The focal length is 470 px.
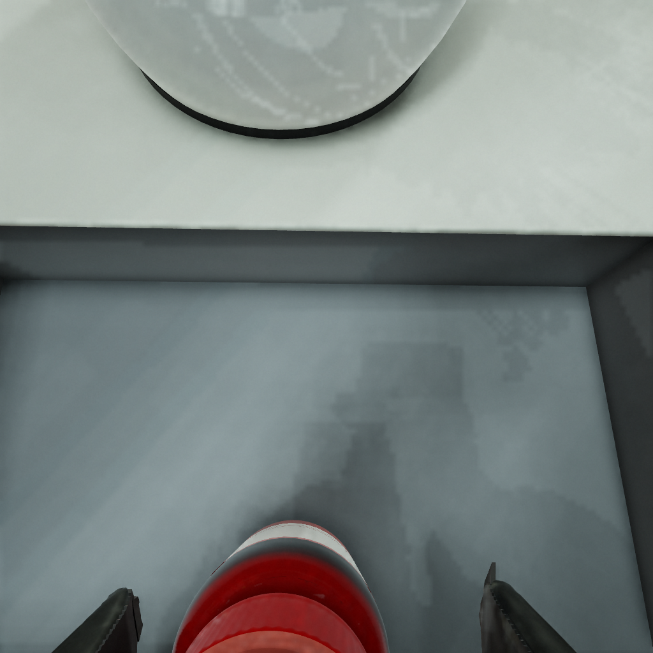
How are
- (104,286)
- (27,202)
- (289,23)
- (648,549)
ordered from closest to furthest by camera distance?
1. (289,23)
2. (27,202)
3. (648,549)
4. (104,286)

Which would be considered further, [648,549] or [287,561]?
[648,549]

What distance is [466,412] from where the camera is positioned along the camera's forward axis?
170 mm

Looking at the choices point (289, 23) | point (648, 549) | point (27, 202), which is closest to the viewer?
point (289, 23)

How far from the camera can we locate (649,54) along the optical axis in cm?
14.3

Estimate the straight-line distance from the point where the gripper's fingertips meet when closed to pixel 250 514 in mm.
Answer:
67

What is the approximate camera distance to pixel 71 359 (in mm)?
170

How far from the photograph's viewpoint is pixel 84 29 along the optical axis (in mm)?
138

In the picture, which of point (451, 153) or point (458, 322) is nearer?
point (451, 153)

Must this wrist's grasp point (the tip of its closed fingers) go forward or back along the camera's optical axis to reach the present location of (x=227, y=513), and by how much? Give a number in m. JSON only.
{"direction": "forward", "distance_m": 0.063}

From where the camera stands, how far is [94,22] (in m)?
0.139

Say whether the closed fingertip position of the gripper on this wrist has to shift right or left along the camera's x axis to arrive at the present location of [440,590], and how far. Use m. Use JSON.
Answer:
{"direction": "right", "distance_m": 0.039}

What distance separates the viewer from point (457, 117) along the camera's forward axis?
0.133m

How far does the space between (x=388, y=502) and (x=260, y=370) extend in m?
0.064

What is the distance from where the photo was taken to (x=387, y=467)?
0.163 meters

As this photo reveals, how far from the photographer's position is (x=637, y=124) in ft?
0.442

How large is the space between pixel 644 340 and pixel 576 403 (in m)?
0.032

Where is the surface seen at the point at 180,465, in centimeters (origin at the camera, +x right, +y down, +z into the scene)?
(-5.0, 4.7, 16.1)

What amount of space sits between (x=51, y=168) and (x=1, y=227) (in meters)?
0.035

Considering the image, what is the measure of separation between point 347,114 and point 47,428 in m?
0.142

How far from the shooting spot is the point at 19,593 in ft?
0.483

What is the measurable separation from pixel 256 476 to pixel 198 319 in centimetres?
6.1

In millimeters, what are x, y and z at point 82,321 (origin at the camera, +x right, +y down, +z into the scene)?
(-91, -2, 175)

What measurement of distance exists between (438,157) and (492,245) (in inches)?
1.57

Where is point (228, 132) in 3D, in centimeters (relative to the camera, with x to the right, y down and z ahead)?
(-2.7, -5.3, 12.9)

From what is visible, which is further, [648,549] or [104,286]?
[104,286]

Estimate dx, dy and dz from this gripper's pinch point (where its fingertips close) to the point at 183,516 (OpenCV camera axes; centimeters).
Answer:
(-4.4, 0.7, 6.2)
